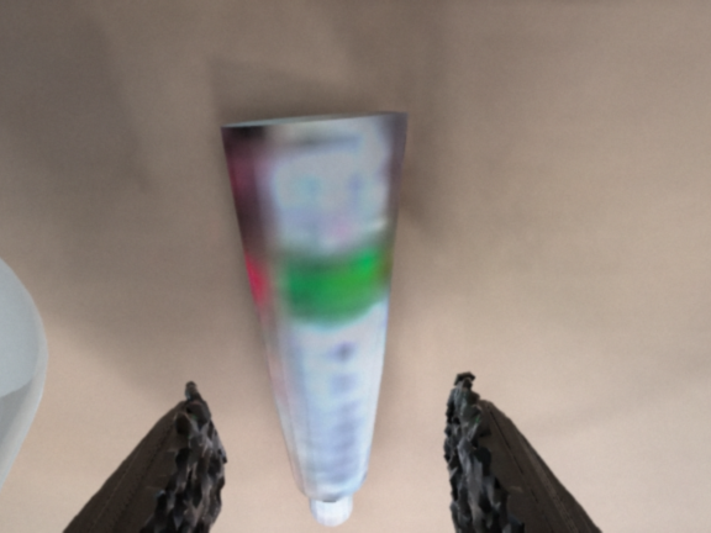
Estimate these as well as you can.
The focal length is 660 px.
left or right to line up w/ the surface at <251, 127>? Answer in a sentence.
Horizontally, the surface at <251, 127> is offset from the gripper to the left.
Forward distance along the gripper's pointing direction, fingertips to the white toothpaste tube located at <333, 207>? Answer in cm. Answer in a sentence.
For the fingertips to be even with the white toothpaste tube located at <333, 207>, the arm must advance 1.6 cm.
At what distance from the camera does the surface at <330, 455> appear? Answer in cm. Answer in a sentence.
The surface at <330, 455> appears at a camera distance of 12.5 cm.
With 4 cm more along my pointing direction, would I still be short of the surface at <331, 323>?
No.
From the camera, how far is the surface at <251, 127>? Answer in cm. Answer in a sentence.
The camera sees the surface at <251, 127> at a depth of 8.5 cm.
